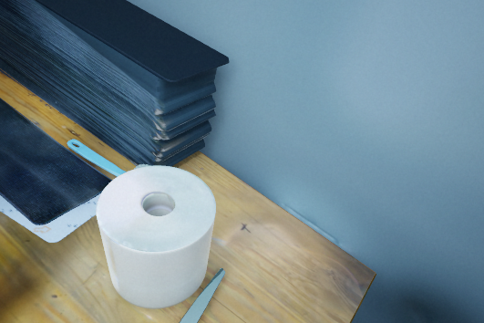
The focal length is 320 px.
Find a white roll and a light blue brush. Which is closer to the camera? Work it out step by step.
White roll: pixel (137, 237), depth ≈ 26.5 cm
Light blue brush: pixel (100, 163), depth ≈ 44.1 cm
Depths: 26.5 < 44.1
Closer to the camera: white roll
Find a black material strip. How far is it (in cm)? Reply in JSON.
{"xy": [51, 187], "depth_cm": 40.2}
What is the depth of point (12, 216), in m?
0.37
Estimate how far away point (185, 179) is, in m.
0.32
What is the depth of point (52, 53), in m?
0.44
